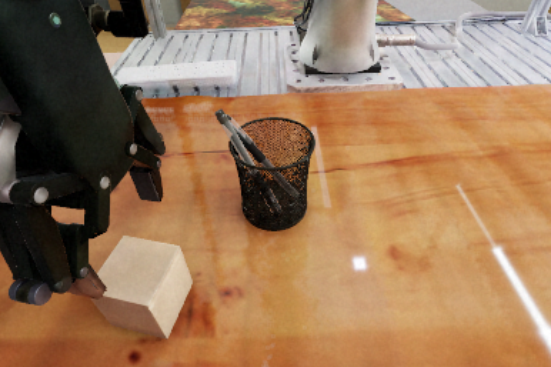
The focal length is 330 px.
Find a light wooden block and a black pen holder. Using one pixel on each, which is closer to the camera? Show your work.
Light wooden block: pixel (140, 272), depth ≈ 28.5 cm
Black pen holder: pixel (264, 223), depth ≈ 39.9 cm
Compare the depths: 28.5 < 39.9
Answer: light wooden block
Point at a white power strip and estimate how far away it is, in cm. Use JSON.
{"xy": [219, 74], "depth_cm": 64.3}
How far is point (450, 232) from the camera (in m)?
0.383
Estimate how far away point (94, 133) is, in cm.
18.1
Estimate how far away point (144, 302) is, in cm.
26.5
